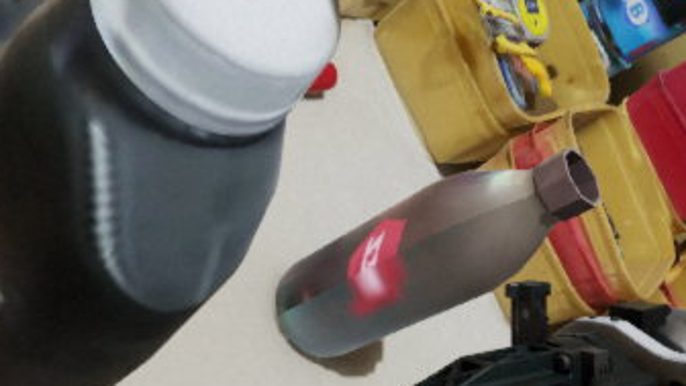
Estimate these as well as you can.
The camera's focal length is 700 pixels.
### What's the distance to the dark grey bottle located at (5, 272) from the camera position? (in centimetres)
approx. 16.3cm

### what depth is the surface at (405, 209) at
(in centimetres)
approx. 35.4cm

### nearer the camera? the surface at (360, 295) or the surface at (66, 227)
the surface at (66, 227)

